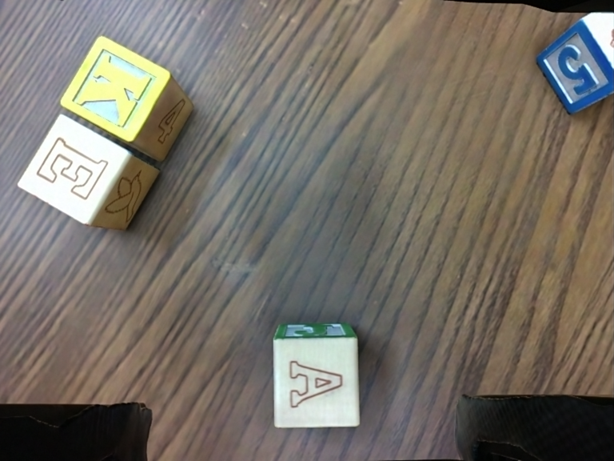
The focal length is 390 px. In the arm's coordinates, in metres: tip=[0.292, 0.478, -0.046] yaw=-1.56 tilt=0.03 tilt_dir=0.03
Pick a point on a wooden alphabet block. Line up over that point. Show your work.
Wooden alphabet block: at (316, 354)
Where the gripper would land: (303, 376)
Gap right in the picture ≈ 0.004 m
Gap up in the picture ≈ 0.007 m
Picture right, in the arm's axes = (cos(yaw), sin(yaw)) = (cos(-1.56), sin(-1.56)) = (0.011, -1.000)
Picture up, in the arm's axes = (-sin(yaw), cos(yaw)) = (1.000, 0.011)
Move = gap right · picture right + gap up · picture up = 0.004 · (0.011, -1.000) + 0.007 · (1.000, 0.011) = (0.007, -0.004) m
Goal = tip + move = (0.292, 0.478) + (0.007, -0.004) = (0.299, 0.474) m
Distance to move = √(0.007² + (-0.004)²) = 0.008 m
Lined up before the move (within 0.02 m)? 0.008 < 0.02, so yes
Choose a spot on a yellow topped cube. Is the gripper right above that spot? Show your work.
Yellow topped cube: at (141, 115)
Where the gripper would land: (303, 376)
Gap right in the picture ≈ -0.058 m
Gap up in the picture ≈ 0.091 m
Picture right, in the arm's axes = (cos(yaw), sin(yaw)) = (cos(-1.56), sin(-1.56)) = (0.011, -1.000)
Picture up, in the arm's axes = (-sin(yaw), cos(yaw)) = (1.000, 0.011)
Move = gap right · picture right + gap up · picture up = -0.058 · (0.011, -1.000) + 0.091 · (1.000, 0.011) = (0.090, 0.059) m
Goal = tip + move = (0.292, 0.478) + (0.090, 0.059) = (0.382, 0.537) m
Distance to move = √(0.090² + 0.059²) = 0.108 m
Lined up (within 0.02 m)? 0.108 ≥ 0.02, so no
